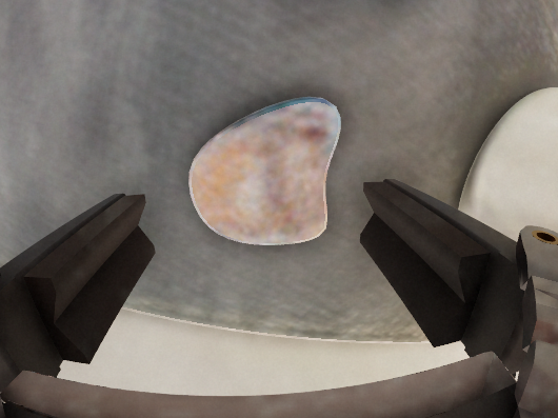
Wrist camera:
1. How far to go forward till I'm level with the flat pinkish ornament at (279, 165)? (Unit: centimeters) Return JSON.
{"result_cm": 0.5}
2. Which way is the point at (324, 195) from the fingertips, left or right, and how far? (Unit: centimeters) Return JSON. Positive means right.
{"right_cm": 2.7}
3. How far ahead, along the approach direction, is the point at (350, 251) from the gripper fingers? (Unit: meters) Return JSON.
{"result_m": 0.015}
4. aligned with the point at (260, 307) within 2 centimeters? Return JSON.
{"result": false}
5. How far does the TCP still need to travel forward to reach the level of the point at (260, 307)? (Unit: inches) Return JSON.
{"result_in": 0.8}
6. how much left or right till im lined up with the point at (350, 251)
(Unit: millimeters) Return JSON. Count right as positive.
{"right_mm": 43}
